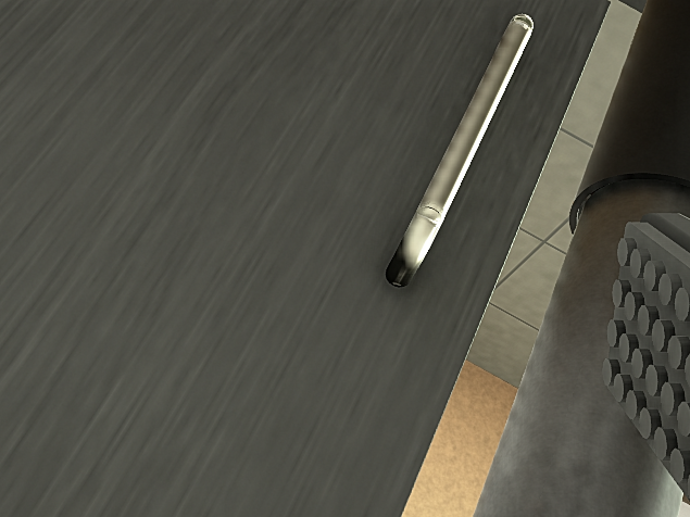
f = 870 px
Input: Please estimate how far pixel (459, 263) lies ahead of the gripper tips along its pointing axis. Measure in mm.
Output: 211 mm.
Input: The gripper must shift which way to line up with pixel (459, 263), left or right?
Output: Right.
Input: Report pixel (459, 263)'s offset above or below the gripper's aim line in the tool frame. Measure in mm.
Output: 67 mm down.
